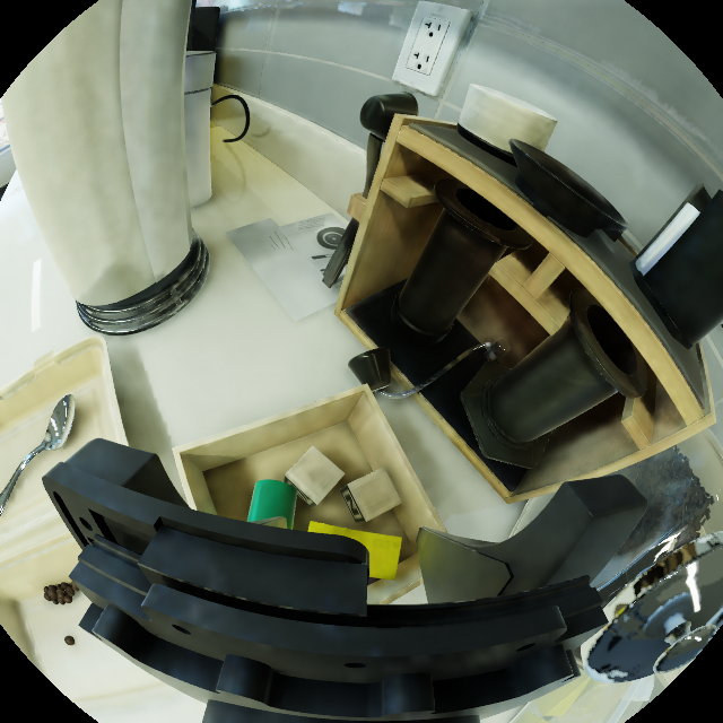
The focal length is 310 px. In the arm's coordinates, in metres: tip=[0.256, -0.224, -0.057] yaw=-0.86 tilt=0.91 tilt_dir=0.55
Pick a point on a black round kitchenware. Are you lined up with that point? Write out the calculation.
Black round kitchenware: at (582, 211)
Spot straight below the gripper: (339, 530)
Error right in the image ≈ 0.067 m
Error up in the image ≈ 0.116 m
Image right, in the arm's axes = (cos(yaw), sin(yaw)) = (cos(-0.86), sin(-0.86)) = (0.652, -0.758)
Image up, in the arm's axes = (-sin(yaw), cos(yaw)) = (0.758, 0.652)
Move = error right × image right + error up × image up = 0.067 × (0.652, -0.758) + 0.116 × (0.758, 0.652) = (0.132, 0.025) m
Goal = tip + move = (0.256, -0.224) + (0.132, 0.025) = (0.388, -0.199) m
Distance to move = √(0.132² + 0.025²) = 0.134 m
Lined up (within 0.02 m)? 0.134 ≥ 0.02, so no
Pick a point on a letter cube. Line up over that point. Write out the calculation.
Letter cube: at (310, 476)
Spot straight below the gripper: (339, 530)
Error right in the image ≈ -0.022 m
Error up in the image ≈ 0.035 m
Image right, in the arm's axes = (cos(yaw), sin(yaw)) = (cos(-0.86), sin(-0.86)) = (0.652, -0.758)
Image up, in the arm's axes = (-sin(yaw), cos(yaw)) = (0.758, 0.652)
Move = error right × image right + error up × image up = -0.022 × (0.652, -0.758) + 0.035 × (0.758, 0.652) = (0.012, 0.039) m
Goal = tip + move = (0.256, -0.224) + (0.012, 0.039) = (0.268, -0.185) m
Distance to move = √(0.012² + 0.039²) = 0.041 m
Lined up to begin with (within 0.02 m)? 0.041 ≥ 0.02, so no
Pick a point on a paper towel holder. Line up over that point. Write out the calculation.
Paper towel holder: at (172, 282)
Spot straight below the gripper: (339, 530)
Error right in the image ≈ -0.180 m
Error up in the image ≈ 0.182 m
Image right, in the arm's axes = (cos(yaw), sin(yaw)) = (cos(-0.86), sin(-0.86)) = (0.652, -0.758)
Image up, in the arm's axes = (-sin(yaw), cos(yaw)) = (0.758, 0.652)
Move = error right × image right + error up × image up = -0.180 × (0.652, -0.758) + 0.182 × (0.758, 0.652) = (0.021, 0.255) m
Goal = tip + move = (0.256, -0.224) + (0.021, 0.255) = (0.277, 0.031) m
Distance to move = √(0.021² + 0.255²) = 0.256 m
Lined up to begin with (within 0.02 m)? 0.256 ≥ 0.02, so no
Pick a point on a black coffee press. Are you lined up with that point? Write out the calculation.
Black coffee press: at (576, 360)
Spot straight below the gripper: (339, 530)
Error right in the image ≈ 0.120 m
Error up in the image ≈ 0.091 m
Image right, in the arm's axes = (cos(yaw), sin(yaw)) = (cos(-0.86), sin(-0.86)) = (0.652, -0.758)
Image up, in the arm's axes = (-sin(yaw), cos(yaw)) = (0.758, 0.652)
Move = error right × image right + error up × image up = 0.120 × (0.652, -0.758) + 0.091 × (0.758, 0.652) = (0.147, -0.032) m
Goal = tip + move = (0.256, -0.224) + (0.147, -0.032) = (0.403, -0.256) m
Distance to move = √(0.147² + (-0.032)²) = 0.150 m
Lined up (within 0.02 m)? 0.150 ≥ 0.02, so no
